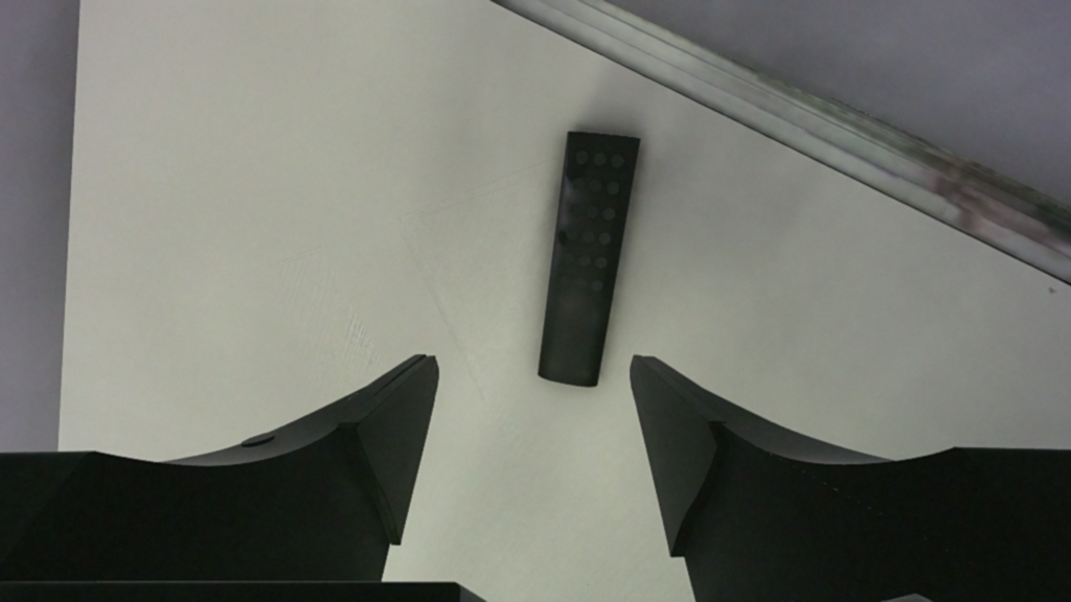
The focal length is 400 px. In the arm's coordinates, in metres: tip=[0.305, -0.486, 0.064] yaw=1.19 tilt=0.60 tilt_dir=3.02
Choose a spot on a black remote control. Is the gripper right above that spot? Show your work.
Black remote control: at (601, 182)
Where the gripper would land: (562, 289)
Gap right in the image ≈ 0.021 m
Gap up in the image ≈ 0.062 m
Image right, in the arm's axes = (cos(yaw), sin(yaw)) = (cos(1.19), sin(1.19)) = (0.372, 0.928)
Image up, in the arm's axes = (-sin(yaw), cos(yaw)) = (-0.928, 0.372)
Move = gap right × image right + gap up × image up = 0.021 × (0.372, 0.928) + 0.062 × (-0.928, 0.372) = (-0.050, 0.043) m
Goal = tip + move = (0.305, -0.486) + (-0.050, 0.043) = (0.255, -0.443) m
Length of the move = √((-0.050)² + 0.043²) = 0.066 m
Lined up (within 0.02 m)? 0.066 ≥ 0.02, so no
